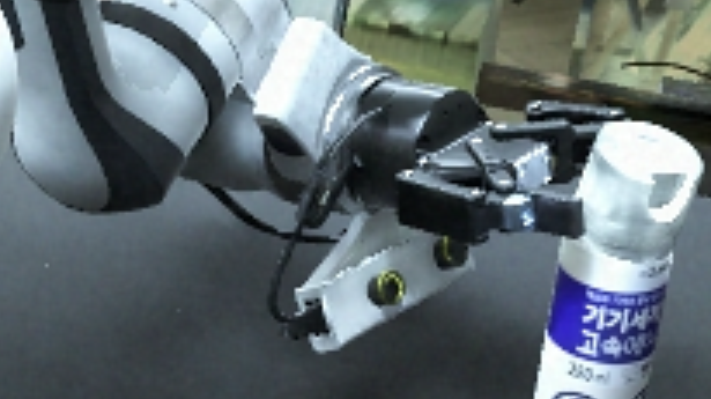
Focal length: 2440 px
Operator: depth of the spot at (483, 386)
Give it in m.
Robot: 1.46m
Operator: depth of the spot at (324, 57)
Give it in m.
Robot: 1.34m
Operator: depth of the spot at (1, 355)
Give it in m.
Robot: 1.43m
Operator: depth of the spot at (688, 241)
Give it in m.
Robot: 1.66m
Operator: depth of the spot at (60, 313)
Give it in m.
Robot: 1.48m
